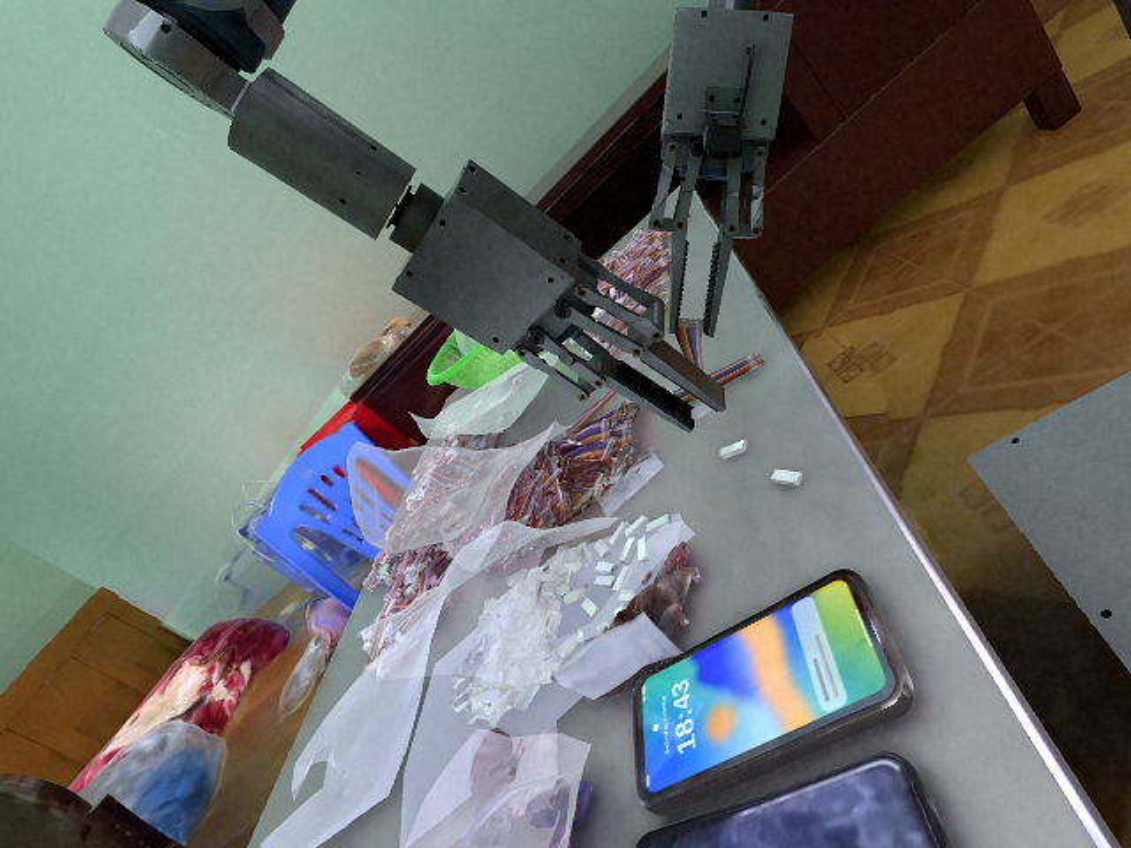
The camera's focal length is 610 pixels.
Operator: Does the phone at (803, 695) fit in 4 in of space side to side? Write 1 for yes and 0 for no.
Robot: 1
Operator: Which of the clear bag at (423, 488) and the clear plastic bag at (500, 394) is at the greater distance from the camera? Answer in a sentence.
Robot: The clear plastic bag is the more distant one.
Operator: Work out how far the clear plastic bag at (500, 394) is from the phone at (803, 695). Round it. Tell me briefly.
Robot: approx 23 in
